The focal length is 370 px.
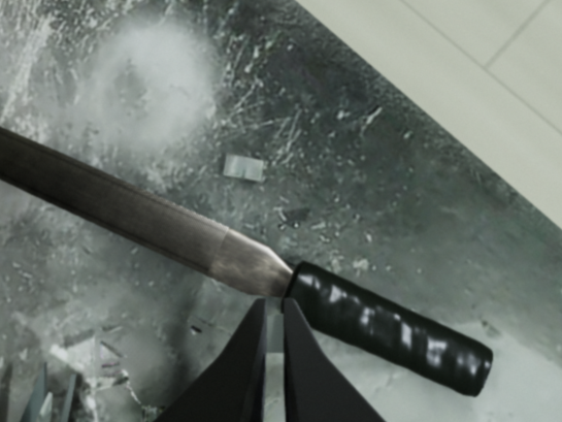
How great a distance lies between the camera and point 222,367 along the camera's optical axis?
0.239ft

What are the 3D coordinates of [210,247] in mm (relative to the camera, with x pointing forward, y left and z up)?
(164, 31, -16)

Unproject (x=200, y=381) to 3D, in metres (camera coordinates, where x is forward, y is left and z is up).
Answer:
(0.068, 0.015, -0.031)

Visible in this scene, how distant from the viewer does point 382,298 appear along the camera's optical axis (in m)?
0.154

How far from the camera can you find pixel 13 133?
17.0 centimetres

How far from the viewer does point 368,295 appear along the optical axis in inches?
6.03

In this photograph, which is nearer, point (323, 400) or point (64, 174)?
point (323, 400)

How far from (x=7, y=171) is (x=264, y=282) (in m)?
0.128

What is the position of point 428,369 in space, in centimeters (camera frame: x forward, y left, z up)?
(14.9, -5.9, -6.3)

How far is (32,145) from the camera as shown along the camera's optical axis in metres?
0.169

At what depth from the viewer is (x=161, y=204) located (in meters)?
0.166

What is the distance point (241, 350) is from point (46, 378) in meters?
0.134

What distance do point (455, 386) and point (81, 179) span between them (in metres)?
0.183

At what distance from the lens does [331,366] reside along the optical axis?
7.3 cm

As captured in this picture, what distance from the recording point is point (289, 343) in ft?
0.271

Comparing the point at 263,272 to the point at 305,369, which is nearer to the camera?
the point at 305,369

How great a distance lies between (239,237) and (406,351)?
8.3 cm

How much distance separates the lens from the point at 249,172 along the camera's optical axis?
0.544 feet

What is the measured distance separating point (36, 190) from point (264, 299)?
0.127m

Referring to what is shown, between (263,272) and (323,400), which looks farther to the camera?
(263,272)

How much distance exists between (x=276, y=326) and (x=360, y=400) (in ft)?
0.178
